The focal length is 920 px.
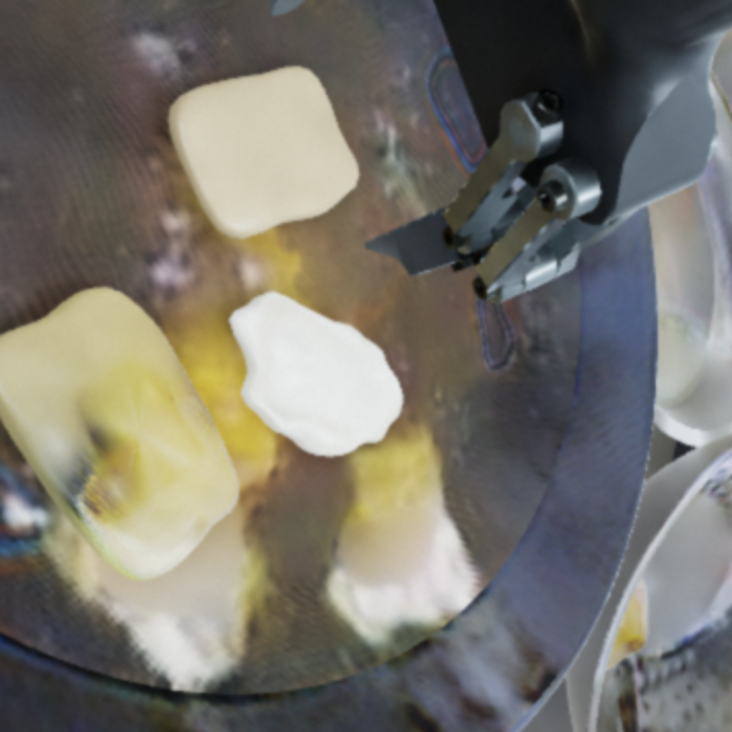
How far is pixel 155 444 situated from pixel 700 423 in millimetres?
451

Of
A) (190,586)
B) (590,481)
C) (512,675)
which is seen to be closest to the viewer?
(190,586)

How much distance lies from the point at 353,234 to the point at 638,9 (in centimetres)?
20.8

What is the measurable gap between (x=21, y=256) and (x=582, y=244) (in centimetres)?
14.4

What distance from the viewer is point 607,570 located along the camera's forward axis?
33.5cm

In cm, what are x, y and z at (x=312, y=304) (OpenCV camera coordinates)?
(-1.7, -2.1, 31.4)

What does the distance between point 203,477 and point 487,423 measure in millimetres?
144

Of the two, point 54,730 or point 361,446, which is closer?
point 54,730

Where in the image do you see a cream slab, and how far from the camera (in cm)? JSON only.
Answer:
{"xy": [238, 126], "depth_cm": 29.5}

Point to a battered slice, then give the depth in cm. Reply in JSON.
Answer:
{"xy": [306, 370], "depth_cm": 29.8}

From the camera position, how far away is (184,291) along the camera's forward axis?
0.916ft

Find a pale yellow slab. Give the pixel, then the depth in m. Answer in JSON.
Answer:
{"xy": [130, 423], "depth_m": 0.248}

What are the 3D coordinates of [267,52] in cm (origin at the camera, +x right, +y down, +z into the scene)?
(-3.3, -10.8, 32.1)

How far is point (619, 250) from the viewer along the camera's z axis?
16.05 inches

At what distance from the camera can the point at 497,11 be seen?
16.2cm

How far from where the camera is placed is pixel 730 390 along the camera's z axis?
2.162 feet

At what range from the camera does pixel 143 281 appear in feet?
0.89

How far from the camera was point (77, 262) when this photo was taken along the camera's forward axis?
0.26 m

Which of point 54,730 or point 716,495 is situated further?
point 716,495

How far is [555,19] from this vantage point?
0.15m
